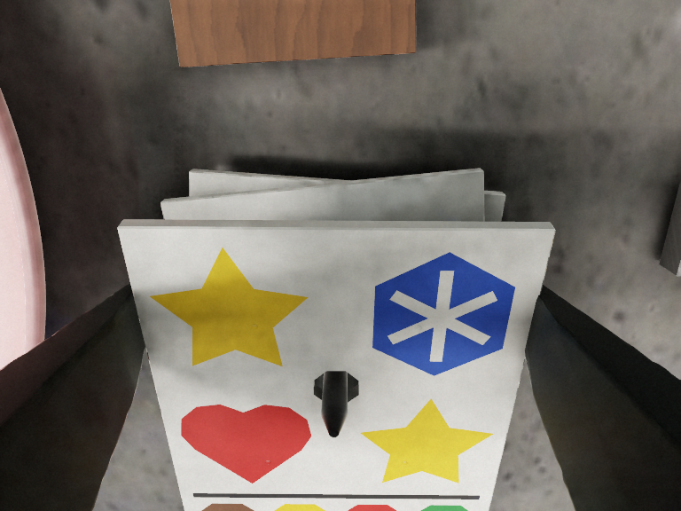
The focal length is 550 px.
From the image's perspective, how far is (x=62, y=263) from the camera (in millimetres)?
144

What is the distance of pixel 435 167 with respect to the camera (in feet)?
0.442

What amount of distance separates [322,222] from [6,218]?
0.080 metres

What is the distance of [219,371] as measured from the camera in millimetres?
108

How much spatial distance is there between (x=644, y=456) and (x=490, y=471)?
5.7 cm

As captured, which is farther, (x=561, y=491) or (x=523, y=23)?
(x=561, y=491)

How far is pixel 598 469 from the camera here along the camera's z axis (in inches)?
3.19

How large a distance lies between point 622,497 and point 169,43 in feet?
0.401

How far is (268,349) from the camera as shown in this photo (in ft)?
0.343

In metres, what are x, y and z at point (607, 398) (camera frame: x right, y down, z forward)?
(0.037, 0.020, 0.077)

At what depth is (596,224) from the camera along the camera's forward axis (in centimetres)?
13.9

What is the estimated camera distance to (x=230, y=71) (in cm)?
12.7

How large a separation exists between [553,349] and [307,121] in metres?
0.075

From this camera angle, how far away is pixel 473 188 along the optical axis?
0.122 meters

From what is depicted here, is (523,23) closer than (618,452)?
No

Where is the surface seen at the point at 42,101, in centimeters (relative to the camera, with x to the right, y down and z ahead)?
(-7.0, -3.6, 13.0)

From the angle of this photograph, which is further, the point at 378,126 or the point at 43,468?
the point at 378,126
